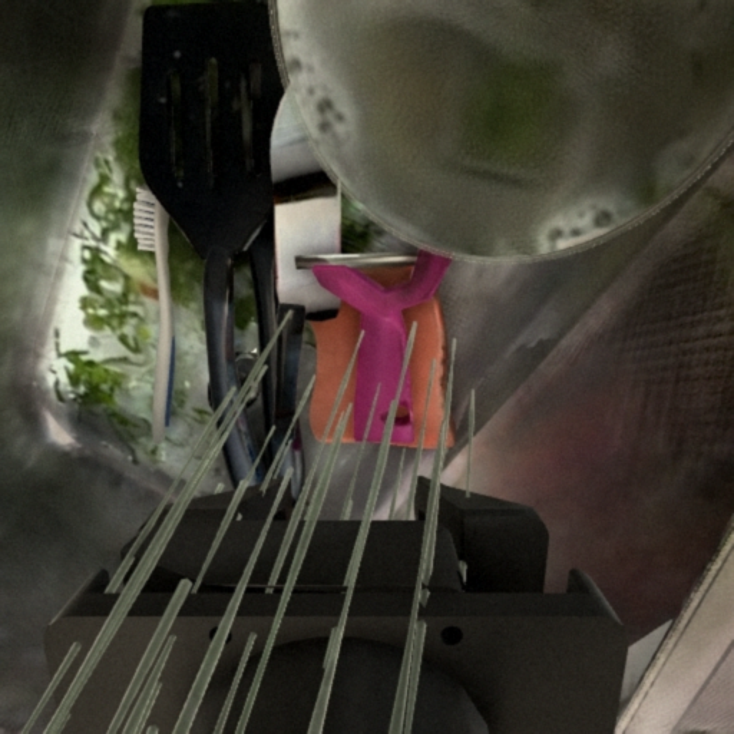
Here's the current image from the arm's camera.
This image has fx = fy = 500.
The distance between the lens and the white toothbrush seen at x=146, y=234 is 26.9cm.
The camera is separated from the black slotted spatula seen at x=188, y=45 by 23.1cm.
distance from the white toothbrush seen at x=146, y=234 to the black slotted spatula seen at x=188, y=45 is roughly 9.4cm
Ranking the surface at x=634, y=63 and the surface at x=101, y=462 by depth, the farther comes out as the surface at x=101, y=462.
